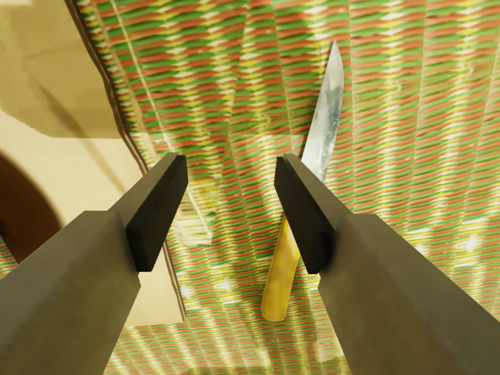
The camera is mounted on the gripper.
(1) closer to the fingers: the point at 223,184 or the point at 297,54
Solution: That's the point at 223,184.
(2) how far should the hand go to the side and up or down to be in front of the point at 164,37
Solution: You'd go 3.6 cm left and 5.2 cm up.
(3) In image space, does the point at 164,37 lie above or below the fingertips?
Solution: The point at 164,37 appears above the fingertips in the photo.
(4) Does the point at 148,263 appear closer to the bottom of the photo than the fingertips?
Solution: Yes.
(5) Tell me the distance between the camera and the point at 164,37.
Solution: Roughly 11.3 cm from the viewpoint.
